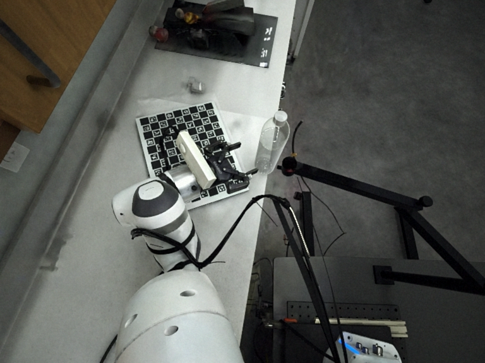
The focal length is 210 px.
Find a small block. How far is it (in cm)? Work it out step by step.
Location: (197, 87)
Endpoints: (187, 83), (205, 88)
Size in the image = √((205 − 187)² + (88 − 83)²) = 19 px
Physical size ≈ 7.3 cm
Distance from the camera = focal length × physical size ÷ size in the image = 210 × 7.3 ÷ 19 = 80.7 cm
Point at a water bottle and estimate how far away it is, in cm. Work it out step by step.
Location: (269, 148)
Endpoints: (259, 142), (282, 150)
Size in the image = √((282 − 259)² + (150 − 142)²) = 24 px
Physical size ≈ 7.0 cm
Distance from the camera = focal length × physical size ÷ size in the image = 210 × 7.0 ÷ 24 = 61.2 cm
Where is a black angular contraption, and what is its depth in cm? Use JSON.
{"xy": [224, 17], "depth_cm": 80.2}
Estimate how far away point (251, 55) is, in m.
0.92
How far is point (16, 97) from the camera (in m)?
0.19
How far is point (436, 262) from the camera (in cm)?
73.1
